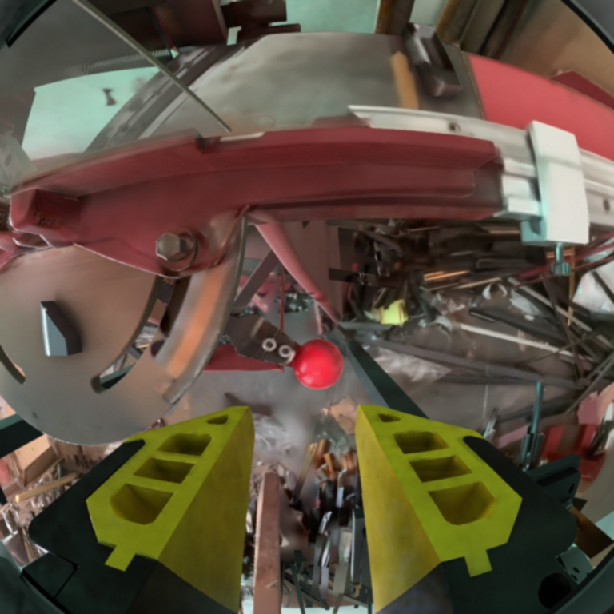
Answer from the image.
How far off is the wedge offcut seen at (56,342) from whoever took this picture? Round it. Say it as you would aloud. sixteen centimetres
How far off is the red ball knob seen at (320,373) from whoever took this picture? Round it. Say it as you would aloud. twenty-three centimetres
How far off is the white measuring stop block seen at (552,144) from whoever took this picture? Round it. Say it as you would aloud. fifteen centimetres
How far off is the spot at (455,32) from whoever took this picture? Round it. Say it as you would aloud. thirty-three centimetres
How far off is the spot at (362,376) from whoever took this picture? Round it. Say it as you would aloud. sixty-seven centimetres
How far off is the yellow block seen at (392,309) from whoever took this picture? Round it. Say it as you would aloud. ninety-nine centimetres
